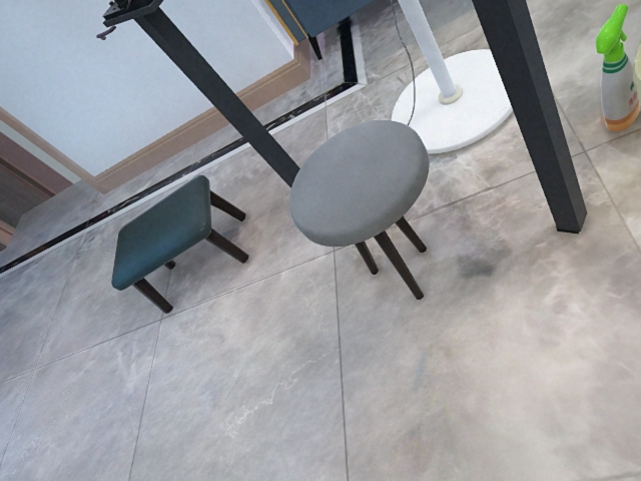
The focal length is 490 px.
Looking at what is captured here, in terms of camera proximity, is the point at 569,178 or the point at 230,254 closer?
the point at 569,178

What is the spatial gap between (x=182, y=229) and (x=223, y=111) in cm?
33.7

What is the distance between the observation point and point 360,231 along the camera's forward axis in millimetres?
836

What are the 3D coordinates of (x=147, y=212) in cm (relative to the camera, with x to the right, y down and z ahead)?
(-51.8, -8.3, 148.2)

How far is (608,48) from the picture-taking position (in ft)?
2.855

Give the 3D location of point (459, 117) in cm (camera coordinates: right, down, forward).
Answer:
(34.5, -30.6, 123.2)

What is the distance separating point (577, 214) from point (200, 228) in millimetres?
870

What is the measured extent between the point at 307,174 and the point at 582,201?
51.1 centimetres

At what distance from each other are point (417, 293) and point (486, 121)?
466 millimetres

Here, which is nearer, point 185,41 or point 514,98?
point 514,98

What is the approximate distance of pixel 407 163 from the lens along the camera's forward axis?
84.9 centimetres

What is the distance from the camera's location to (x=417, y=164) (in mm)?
844

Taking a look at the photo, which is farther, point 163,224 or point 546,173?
point 163,224

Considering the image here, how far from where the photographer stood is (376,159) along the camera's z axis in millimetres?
891

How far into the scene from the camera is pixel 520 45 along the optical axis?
63.1cm

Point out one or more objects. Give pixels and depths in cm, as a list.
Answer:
- green-topped spray bottle (614, 89): 93.0 cm
- small dark green stool (161, 244): 134.0 cm
- small grey round stool (362, 169): 89.6 cm

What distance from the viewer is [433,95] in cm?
132.7

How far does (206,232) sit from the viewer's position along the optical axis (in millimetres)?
1296
